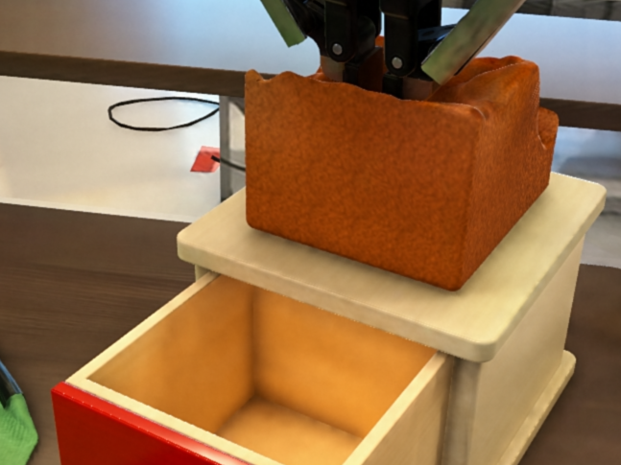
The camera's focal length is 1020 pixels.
Has the spot at pixel (37, 4) got more than 1000 mm of space between it and the camera? True or false?
Answer:
false
How far is the spot at pixel (8, 70) located from the spot at pixel (137, 430)?
Answer:
303 mm
What distance separates the spot at pixel (295, 270) from the camera?
Answer:
416 mm
